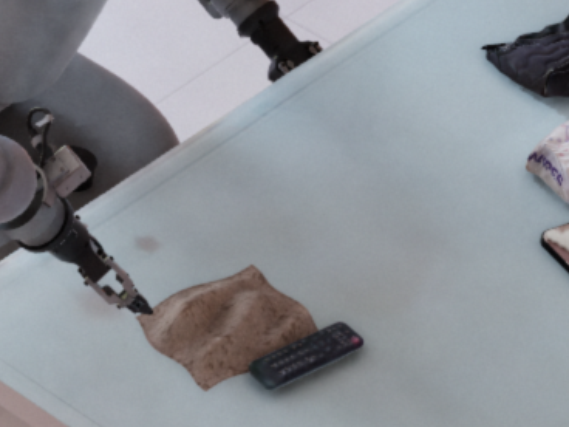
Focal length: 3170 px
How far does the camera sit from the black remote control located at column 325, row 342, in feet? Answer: 12.3 feet
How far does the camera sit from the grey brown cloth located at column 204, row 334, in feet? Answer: 12.2 feet
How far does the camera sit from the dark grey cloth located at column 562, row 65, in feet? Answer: 13.9 feet
